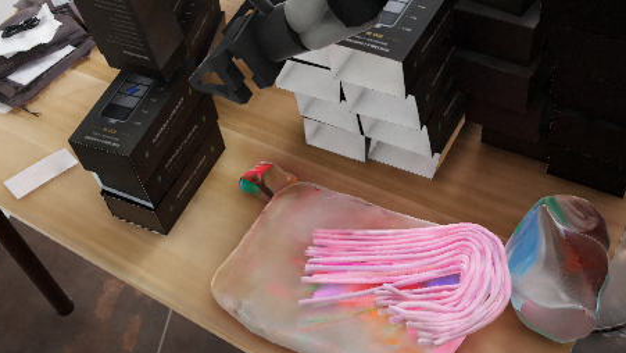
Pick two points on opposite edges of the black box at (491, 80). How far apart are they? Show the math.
True span: about 12.0 cm
Edge pixels: (452, 84), (550, 75)
Span in the image = sqrt((550 - 452)^2 + (84 - 75)^2) = 98 px
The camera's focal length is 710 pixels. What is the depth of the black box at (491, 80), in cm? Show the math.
Distance = focal length * true span / span in the image = 710 * 12.0 / 98 = 86.9 cm
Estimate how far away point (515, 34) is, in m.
0.82
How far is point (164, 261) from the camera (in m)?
1.00
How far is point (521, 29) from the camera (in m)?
0.81
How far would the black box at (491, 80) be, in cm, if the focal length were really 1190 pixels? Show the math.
Distance = focal length * true span / span in the image = 1190 * 12.0 / 98 = 145.7 cm
